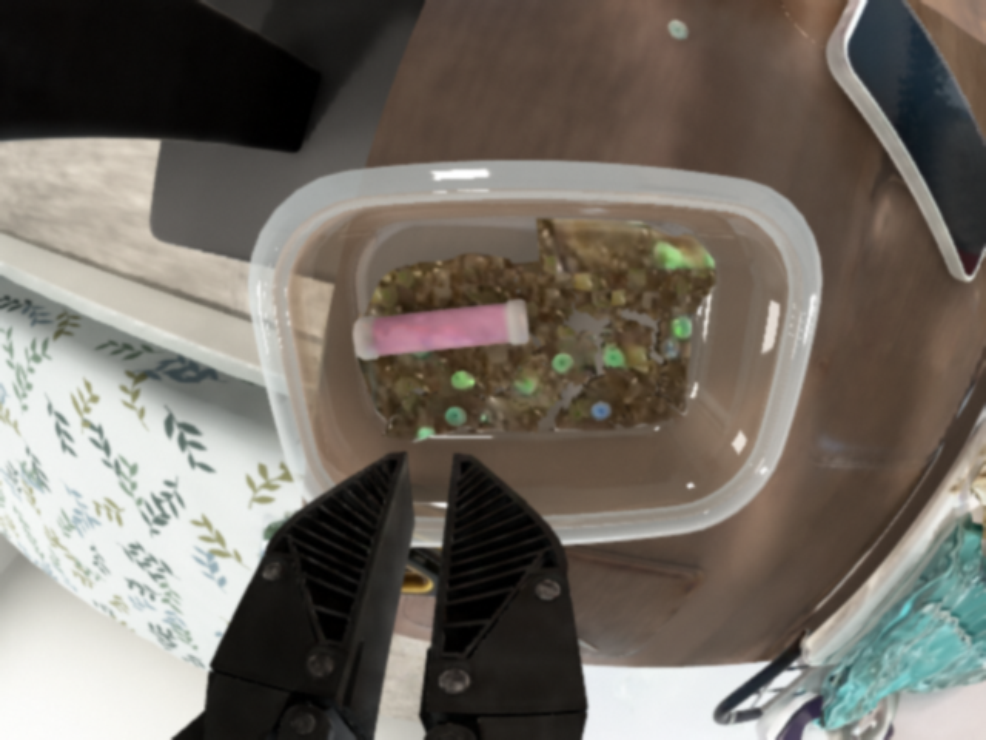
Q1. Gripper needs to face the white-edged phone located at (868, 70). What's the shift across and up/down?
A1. I'd say 6.5 inches right and 6.0 inches up.

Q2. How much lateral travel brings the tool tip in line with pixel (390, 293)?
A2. 0.9 inches left, more or less.

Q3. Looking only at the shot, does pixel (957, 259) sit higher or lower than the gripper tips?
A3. Pixel (957, 259) is higher in the shot.

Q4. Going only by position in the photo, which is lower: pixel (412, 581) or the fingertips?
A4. In the photo, pixel (412, 581) appears lower than the fingertips.

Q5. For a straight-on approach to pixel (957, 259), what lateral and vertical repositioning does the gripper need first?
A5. Shift 10.0 inches right and 3.2 inches up.

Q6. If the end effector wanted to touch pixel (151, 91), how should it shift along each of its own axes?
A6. The fingertips need to go 11.4 inches left, 8.3 inches up and 8.6 inches forward.

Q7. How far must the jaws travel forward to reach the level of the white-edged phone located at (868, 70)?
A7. Looks like 1.7 inches.

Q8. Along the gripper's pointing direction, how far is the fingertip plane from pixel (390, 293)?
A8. It's 1.7 inches.

